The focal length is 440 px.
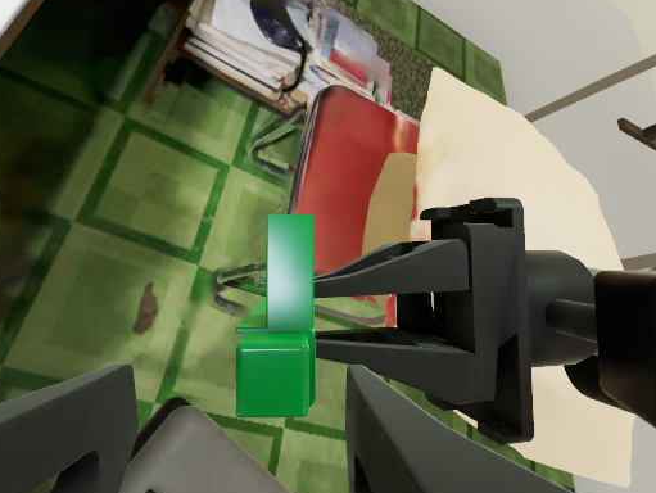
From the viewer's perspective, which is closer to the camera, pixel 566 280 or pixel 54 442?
pixel 54 442

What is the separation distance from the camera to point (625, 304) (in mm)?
136

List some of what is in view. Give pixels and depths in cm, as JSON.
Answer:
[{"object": "green plastic block", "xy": [284, 366], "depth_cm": 9.6}]

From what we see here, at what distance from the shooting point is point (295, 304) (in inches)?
4.22

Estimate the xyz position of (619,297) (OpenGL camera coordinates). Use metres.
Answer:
(0.088, -0.015, -0.139)

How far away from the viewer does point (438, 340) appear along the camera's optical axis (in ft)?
0.674

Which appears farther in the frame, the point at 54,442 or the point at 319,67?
the point at 319,67

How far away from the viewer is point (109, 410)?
0.231ft

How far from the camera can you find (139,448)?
789 millimetres

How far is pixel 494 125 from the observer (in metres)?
0.568

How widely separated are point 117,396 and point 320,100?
0.796 meters

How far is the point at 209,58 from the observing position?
2.930 feet

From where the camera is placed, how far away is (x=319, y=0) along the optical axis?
1163 millimetres

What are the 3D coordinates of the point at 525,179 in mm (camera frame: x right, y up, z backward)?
(202, 71, -460)

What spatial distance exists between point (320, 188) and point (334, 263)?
0.132 metres

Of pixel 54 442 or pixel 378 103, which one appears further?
pixel 378 103

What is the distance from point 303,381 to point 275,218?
3.8 centimetres

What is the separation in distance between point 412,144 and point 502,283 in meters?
0.761
